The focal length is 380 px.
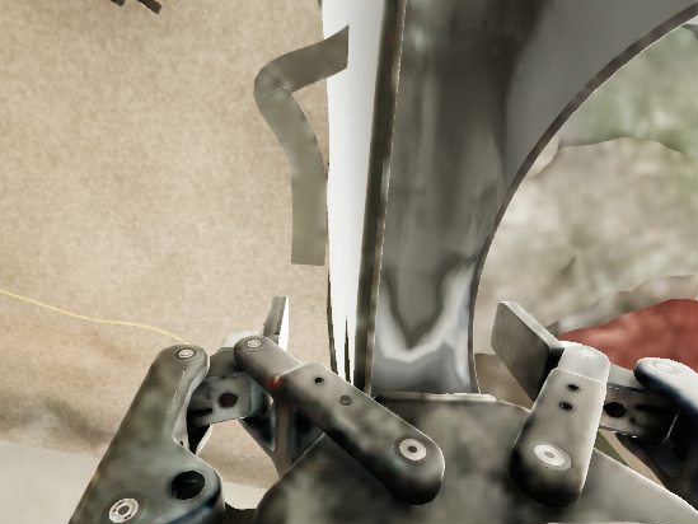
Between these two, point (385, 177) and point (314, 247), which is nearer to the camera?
point (385, 177)

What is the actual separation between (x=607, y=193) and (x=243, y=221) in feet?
1.71

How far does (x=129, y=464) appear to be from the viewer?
0.223 feet

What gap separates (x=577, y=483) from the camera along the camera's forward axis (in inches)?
2.75

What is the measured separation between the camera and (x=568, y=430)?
81mm

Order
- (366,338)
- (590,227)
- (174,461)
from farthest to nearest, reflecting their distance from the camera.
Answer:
(590,227)
(366,338)
(174,461)

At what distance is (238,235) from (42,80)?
0.38m

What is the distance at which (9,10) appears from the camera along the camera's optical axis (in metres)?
0.53

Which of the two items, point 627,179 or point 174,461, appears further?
point 627,179

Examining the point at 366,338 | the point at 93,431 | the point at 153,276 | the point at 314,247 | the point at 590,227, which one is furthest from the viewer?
the point at 93,431

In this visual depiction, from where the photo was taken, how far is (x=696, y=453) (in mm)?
99

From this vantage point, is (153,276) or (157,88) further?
(153,276)

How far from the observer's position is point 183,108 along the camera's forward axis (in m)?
0.59

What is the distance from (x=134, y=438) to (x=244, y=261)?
0.63m

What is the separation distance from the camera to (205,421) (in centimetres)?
10.7

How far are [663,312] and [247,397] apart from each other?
325 mm

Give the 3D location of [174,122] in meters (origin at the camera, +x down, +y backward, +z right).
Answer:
(-0.225, -0.600, -0.284)

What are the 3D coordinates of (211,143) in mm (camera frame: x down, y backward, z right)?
(-195, -614, -229)

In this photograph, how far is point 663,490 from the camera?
0.08 meters

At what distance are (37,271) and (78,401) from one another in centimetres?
28.5

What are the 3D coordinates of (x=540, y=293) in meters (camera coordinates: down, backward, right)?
(0.024, -0.312, 0.149)

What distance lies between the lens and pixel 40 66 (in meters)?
0.56

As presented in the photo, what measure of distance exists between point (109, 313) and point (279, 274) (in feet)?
1.09
